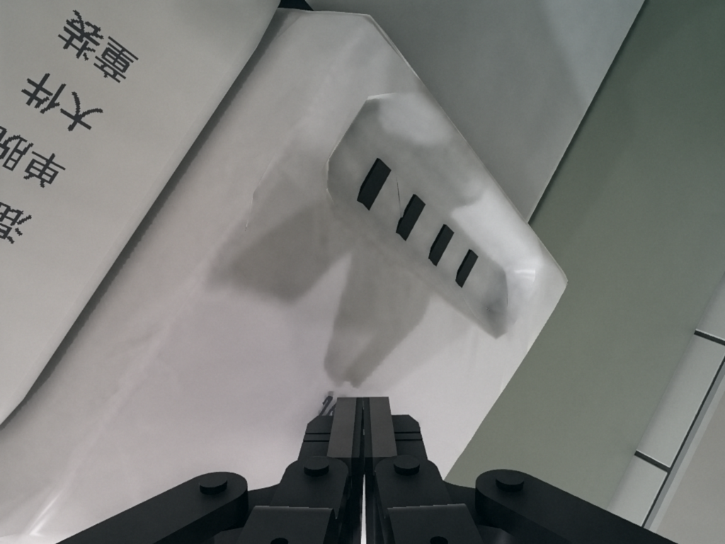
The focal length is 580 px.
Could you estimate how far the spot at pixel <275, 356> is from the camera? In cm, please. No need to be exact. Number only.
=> 14
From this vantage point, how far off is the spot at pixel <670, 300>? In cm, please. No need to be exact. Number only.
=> 51
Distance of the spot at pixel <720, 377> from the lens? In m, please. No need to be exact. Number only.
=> 0.61
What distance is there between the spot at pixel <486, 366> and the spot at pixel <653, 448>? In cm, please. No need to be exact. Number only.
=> 51
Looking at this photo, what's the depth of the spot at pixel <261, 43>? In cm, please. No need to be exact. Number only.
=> 13
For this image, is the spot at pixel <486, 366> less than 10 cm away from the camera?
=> no
